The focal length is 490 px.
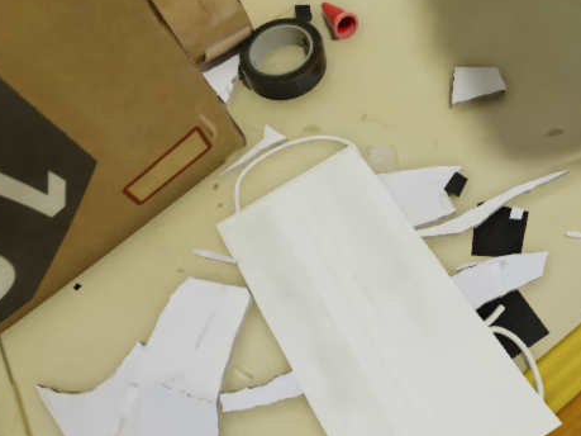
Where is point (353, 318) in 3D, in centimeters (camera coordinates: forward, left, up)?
(24.8, -3.2, -5.1)

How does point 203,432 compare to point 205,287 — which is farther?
point 205,287

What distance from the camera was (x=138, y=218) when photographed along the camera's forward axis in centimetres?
29.6

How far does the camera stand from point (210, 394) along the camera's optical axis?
250mm

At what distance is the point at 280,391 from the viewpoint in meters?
0.243

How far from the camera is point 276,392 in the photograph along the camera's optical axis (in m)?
0.243

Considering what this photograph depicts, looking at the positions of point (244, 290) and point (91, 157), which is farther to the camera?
point (244, 290)

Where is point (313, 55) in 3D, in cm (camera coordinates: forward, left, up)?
(30.9, -1.5, 10.5)

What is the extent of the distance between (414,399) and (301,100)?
0.193m

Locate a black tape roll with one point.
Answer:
(294, 31)

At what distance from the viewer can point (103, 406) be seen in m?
0.259

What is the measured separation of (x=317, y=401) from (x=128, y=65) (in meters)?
0.178

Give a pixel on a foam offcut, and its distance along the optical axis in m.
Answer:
(508, 276), 0.242 m

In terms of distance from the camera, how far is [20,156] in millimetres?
200

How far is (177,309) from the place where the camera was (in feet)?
0.893

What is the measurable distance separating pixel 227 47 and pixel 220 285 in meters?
0.160

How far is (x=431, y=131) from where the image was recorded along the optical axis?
0.290 meters

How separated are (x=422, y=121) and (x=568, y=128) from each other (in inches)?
3.24

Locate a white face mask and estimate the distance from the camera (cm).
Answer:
[387, 375], 23.3 cm

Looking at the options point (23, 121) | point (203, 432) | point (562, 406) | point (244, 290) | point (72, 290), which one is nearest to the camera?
point (23, 121)
